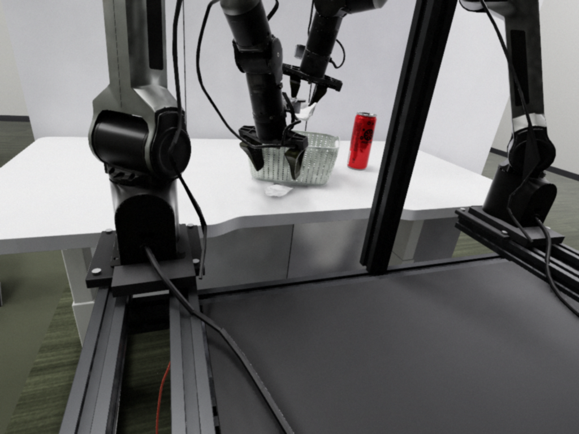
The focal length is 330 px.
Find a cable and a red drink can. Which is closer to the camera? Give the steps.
Cable: pixel (551, 279), depth ~ 48.1 cm
Red drink can: pixel (358, 138), depth ~ 86.8 cm
Depths: 48.1 < 86.8
Answer: cable
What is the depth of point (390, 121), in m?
0.416
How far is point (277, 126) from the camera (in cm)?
59.6
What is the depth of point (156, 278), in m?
0.347
